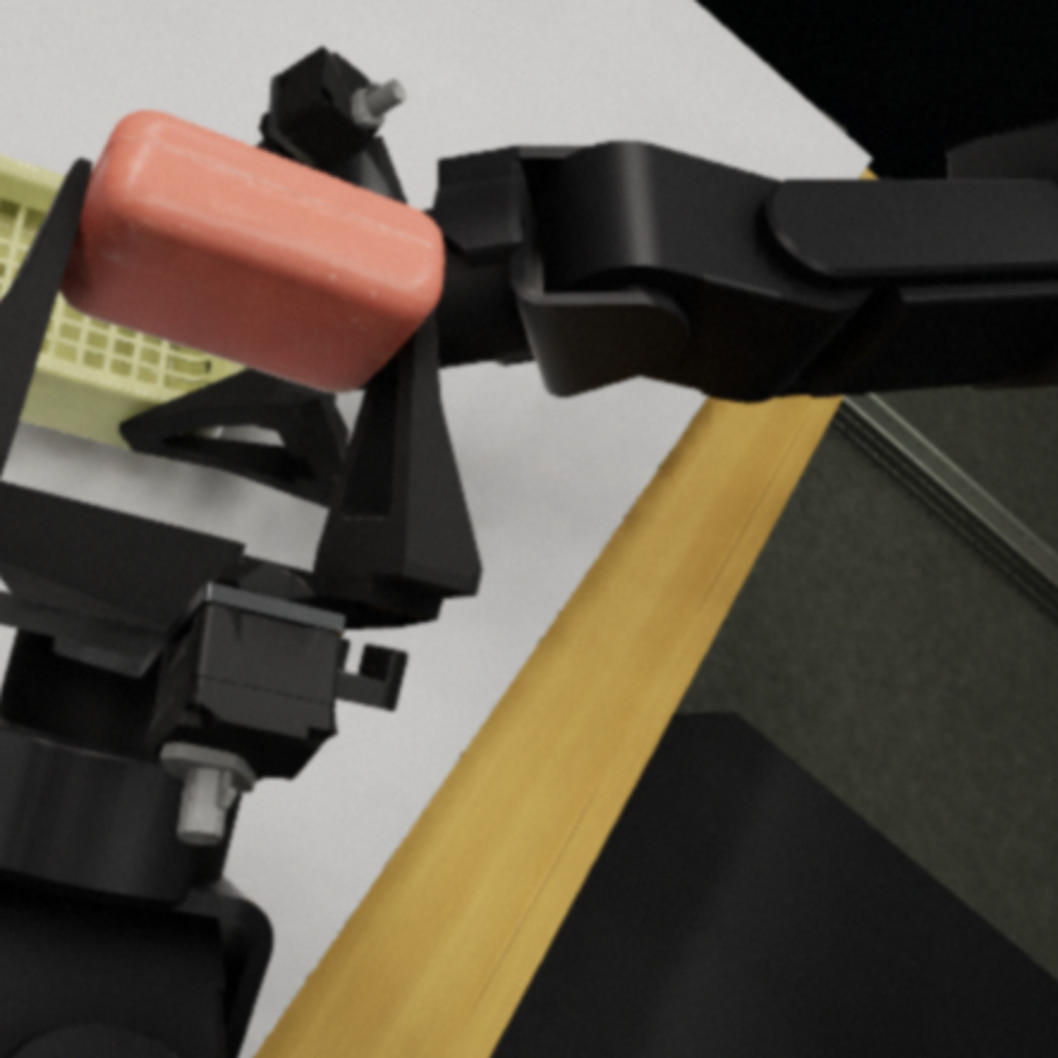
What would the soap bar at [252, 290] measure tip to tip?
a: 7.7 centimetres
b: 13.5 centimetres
a: 7.7 centimetres
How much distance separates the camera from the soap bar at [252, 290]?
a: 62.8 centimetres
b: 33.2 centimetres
b: 33.2 centimetres
